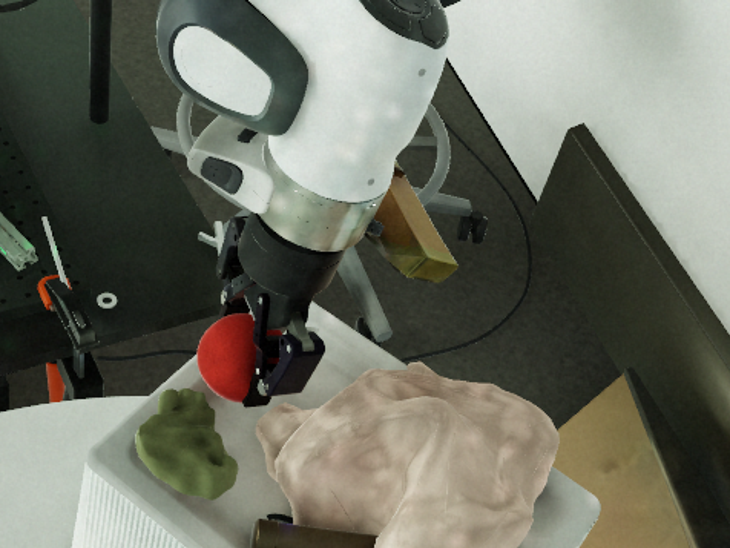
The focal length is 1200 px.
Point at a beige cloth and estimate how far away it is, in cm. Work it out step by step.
Position in the image: (430, 490)
Edge pixels: (257, 423), (533, 520)
Apparent size = sqrt((533 - 257)^2 + (520 - 423)^2) = 293 px
Physical size: about 22.6 cm
Distance = focal length * physical size / apparent size = 1200 * 22.6 / 293 = 92.6 cm
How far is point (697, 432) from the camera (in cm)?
210.7
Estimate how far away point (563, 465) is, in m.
2.104
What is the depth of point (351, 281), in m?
2.173
